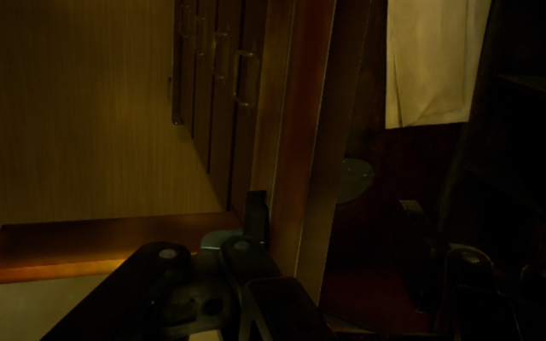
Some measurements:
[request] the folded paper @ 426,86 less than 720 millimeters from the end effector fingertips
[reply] Yes.
